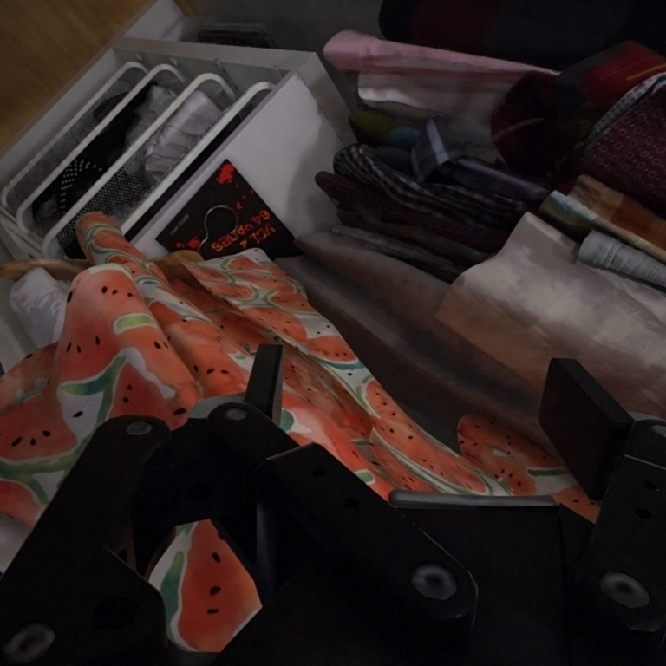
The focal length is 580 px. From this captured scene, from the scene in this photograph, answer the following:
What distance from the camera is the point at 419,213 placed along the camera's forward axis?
65.8cm

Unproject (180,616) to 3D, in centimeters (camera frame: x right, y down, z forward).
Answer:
(-6.7, 12.5, 25.3)

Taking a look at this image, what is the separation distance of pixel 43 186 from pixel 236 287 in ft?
2.05

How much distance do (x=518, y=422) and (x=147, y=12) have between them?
134.3 cm

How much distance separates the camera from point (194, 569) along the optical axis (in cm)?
26.2

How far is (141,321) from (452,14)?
553 millimetres

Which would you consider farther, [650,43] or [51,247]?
[51,247]

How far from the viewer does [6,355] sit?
0.54 metres

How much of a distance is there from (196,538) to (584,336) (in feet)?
1.02

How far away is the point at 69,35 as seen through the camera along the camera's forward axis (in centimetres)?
137.9

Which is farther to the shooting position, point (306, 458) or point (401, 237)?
point (401, 237)

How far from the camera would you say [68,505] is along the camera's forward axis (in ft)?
0.30

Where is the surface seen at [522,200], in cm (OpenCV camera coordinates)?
(19.0, -13.3, 57.8)

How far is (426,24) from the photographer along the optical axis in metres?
0.69

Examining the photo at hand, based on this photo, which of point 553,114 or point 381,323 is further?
point 381,323

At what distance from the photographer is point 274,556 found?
101 mm

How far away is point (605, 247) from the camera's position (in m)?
0.42
